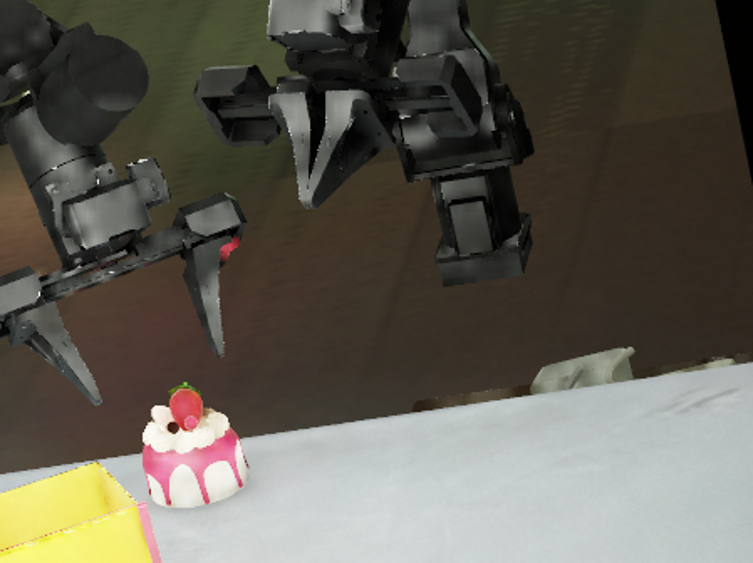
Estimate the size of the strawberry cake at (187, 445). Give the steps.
True span ≈ 6.4 cm
Opposite edges: (142, 462), (233, 430)
Apparent span = sqrt((233 - 142)^2 + (462 - 430)^2) = 96 px
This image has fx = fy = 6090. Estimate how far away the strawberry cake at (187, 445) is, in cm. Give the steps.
Depth = focal length * true span / apparent span = 6090 * 6.4 / 96 = 406.0 cm
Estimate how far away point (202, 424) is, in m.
4.071
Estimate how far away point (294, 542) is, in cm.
396.8
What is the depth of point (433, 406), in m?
4.666
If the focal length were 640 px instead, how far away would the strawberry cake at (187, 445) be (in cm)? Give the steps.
Depth = focal length * true span / apparent span = 640 * 6.4 / 96 = 42.7 cm
